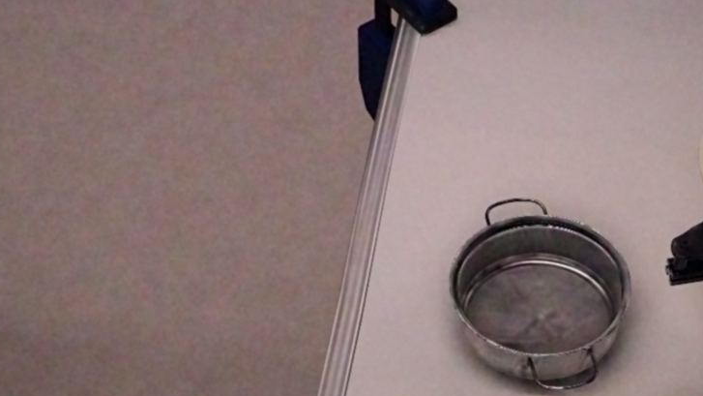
the silver pot at (512,320) depth estimate (m) = 1.29
lens-to-point (229,121) distance (m) = 2.42
measured depth of point (14,141) (m) = 2.40
depth reading for point (184,152) (m) = 2.39
